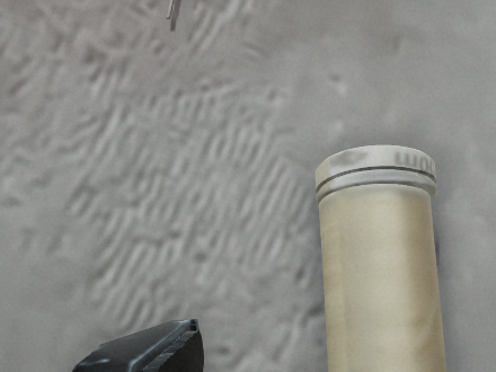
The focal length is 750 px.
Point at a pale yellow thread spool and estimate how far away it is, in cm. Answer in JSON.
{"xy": [379, 192], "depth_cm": 10.4}
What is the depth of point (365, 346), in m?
0.099
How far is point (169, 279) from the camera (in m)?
0.120
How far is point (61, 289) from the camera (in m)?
0.117
